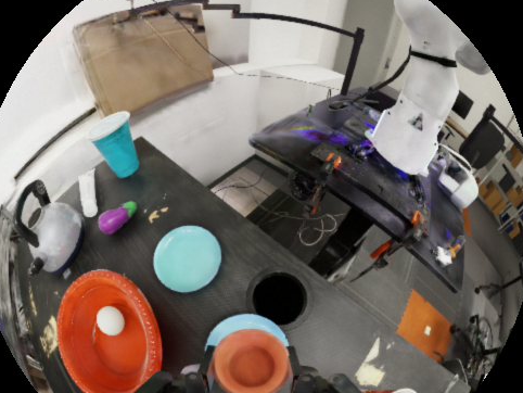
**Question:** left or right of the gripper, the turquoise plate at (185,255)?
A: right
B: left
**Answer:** B

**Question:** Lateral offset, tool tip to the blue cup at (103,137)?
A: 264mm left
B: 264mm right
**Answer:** A

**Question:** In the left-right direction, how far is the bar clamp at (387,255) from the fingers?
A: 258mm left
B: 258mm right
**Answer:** B

